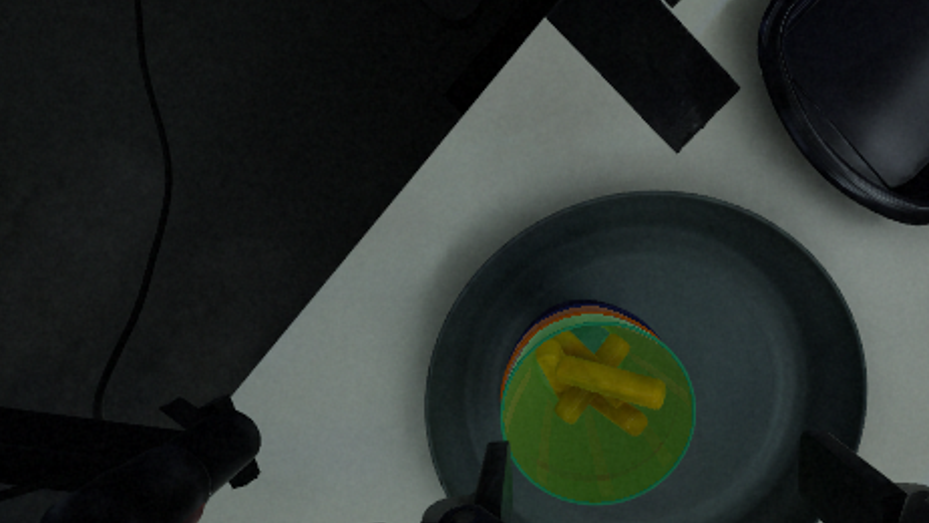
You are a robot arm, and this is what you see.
[request] Give the distance from the end effector fingertips to the toy chip at (564, 371). Report lengths in centimetres.
[reply] 7.4 cm
[request] Left or right: which way must the jaws travel to line up with pixel (895, 421)?
[reply] right
[request] For pointing straight at pixel (630, 11), is the needed shift up or down in the camera frame?
[reply] up
[request] How much reach is still needed along the approach axis to get level with pixel (895, 421) in centimetres?
[reply] 16.2 cm
[request] Along the tool's pointing axis, how far past the tip is pixel (630, 11) in centimetres?
[reply] 15.4 cm
